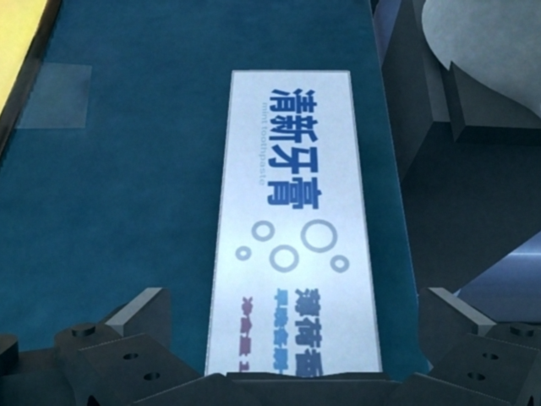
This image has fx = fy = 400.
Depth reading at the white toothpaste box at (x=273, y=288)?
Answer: 0.139m.
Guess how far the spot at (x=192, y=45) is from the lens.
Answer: 0.259m.
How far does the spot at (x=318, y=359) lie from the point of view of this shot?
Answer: 0.127m.
